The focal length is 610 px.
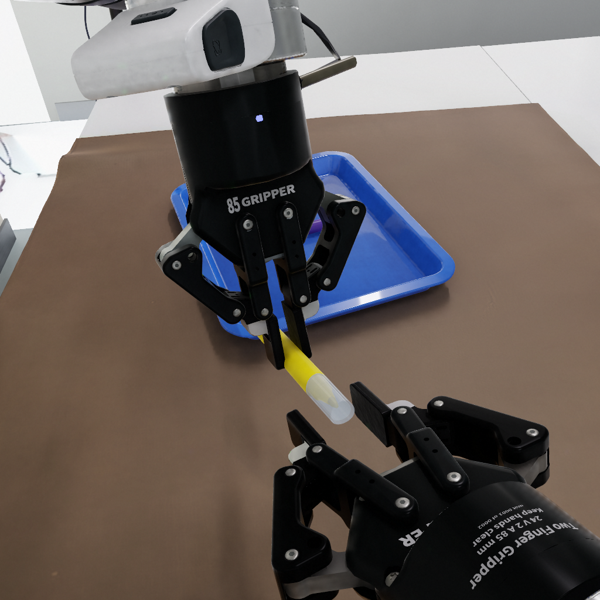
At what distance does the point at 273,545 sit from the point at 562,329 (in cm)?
47.8

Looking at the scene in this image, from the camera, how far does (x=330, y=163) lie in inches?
34.51

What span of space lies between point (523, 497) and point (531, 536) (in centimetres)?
2.0

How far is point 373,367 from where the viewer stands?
1.956 feet

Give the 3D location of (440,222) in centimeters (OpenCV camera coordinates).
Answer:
(18.1, -9.9, 77.8)

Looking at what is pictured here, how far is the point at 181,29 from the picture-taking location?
0.245m

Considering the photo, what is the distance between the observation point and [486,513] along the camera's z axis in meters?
0.204

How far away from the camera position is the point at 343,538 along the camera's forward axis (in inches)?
18.30

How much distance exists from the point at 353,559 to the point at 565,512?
7.9cm

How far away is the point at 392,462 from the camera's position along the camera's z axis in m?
0.514

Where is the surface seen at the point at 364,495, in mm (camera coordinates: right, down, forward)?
(27, 82, 252)

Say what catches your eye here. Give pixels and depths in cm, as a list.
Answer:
- yellow pen (293, 359): 38.0 cm

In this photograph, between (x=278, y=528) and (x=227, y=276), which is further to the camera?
(x=227, y=276)

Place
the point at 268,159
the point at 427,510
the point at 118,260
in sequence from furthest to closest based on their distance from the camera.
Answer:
the point at 118,260
the point at 268,159
the point at 427,510

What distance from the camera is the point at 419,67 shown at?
122.8 cm

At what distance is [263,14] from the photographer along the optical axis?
284 millimetres

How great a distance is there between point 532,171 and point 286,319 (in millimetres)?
617

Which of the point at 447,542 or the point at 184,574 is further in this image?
the point at 184,574
